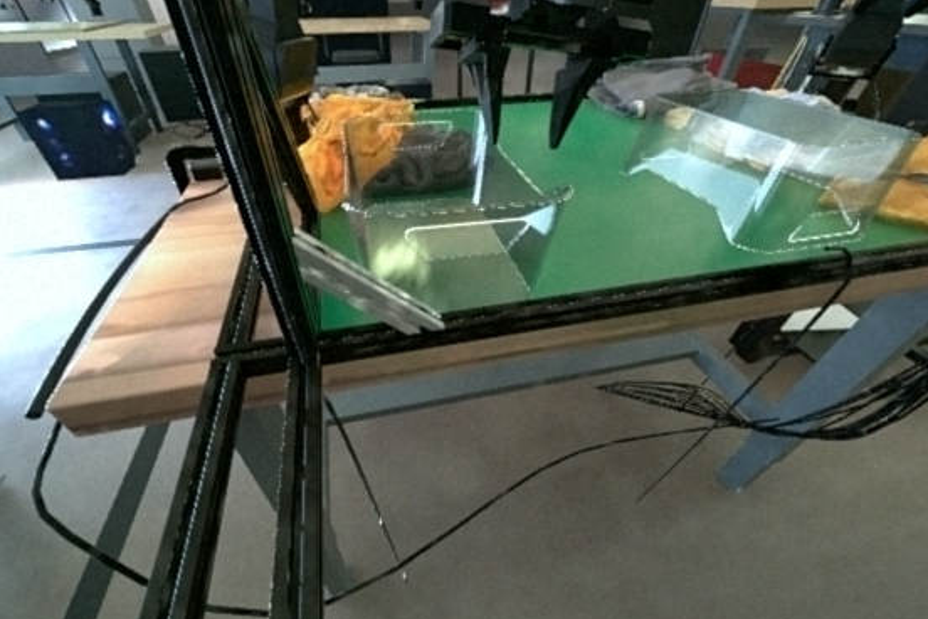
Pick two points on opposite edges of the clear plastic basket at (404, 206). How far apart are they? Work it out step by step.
True span: about 15.3 cm
Edge pixels: (345, 211), (564, 211)
Apparent span = 564 - 345 = 219 px
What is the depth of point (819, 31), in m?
1.01
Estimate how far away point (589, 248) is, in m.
0.42
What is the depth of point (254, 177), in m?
0.20
